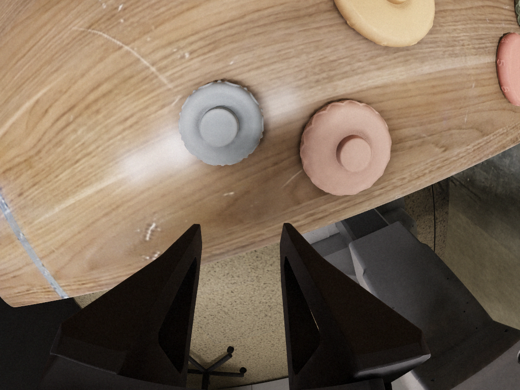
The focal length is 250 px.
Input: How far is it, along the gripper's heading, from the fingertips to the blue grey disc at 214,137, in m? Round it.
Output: 0.07 meters
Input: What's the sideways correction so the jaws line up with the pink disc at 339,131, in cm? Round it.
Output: right: 7 centimeters
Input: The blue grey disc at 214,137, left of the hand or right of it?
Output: left
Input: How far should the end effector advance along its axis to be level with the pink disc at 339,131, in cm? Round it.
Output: 8 centimeters
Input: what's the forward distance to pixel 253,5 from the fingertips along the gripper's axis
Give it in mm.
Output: 116 millimeters
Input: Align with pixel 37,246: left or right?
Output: left
